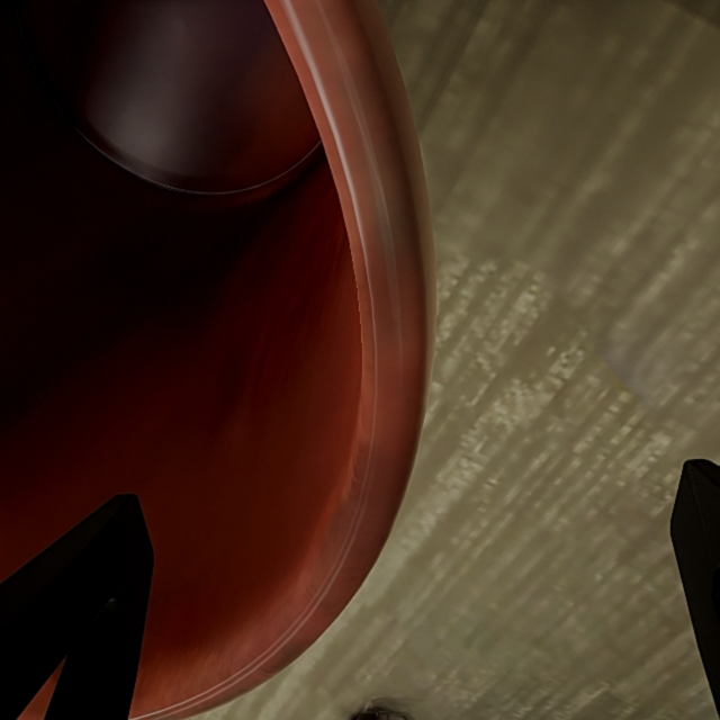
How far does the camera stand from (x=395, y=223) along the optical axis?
0.399ft

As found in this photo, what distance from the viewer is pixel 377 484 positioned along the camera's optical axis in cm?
15.1

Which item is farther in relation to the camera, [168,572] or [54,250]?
[54,250]

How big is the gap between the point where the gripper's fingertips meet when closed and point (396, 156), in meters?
0.053

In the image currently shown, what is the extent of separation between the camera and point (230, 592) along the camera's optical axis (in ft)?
0.715

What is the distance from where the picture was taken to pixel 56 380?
0.344 meters

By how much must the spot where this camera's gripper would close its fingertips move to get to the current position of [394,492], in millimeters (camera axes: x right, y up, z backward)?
(0, -4, -39)

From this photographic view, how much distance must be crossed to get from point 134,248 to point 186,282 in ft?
0.148

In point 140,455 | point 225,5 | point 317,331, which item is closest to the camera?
point 317,331

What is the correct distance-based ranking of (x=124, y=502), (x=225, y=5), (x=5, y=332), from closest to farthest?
(x=124, y=502) → (x=5, y=332) → (x=225, y=5)

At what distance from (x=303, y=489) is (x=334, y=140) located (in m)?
0.116

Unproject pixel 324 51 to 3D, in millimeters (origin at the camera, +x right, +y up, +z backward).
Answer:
(-5, 43, -108)

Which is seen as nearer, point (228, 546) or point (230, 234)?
point (228, 546)

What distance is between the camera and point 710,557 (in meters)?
0.100

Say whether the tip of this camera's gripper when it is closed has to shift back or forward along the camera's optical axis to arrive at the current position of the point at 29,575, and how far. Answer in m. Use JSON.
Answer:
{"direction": "back", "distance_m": 0.026}

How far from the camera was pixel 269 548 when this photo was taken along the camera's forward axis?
0.695 feet

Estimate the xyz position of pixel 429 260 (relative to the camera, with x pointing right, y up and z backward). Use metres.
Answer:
(0.012, 0.017, -0.134)

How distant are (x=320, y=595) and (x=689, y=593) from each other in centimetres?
8.7

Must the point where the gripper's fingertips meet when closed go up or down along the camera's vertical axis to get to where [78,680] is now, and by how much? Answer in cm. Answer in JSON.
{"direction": "down", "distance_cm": 1.9}

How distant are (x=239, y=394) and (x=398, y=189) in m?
0.194

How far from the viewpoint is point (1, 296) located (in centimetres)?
36.6

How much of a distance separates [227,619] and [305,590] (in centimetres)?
4.6

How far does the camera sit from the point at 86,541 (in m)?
0.096

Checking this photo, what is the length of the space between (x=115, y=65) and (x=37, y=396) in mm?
190

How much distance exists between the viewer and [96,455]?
1.022 ft

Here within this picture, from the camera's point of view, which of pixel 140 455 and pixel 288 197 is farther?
pixel 288 197

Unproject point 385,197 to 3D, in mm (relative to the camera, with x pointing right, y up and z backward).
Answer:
(4, 25, -119)
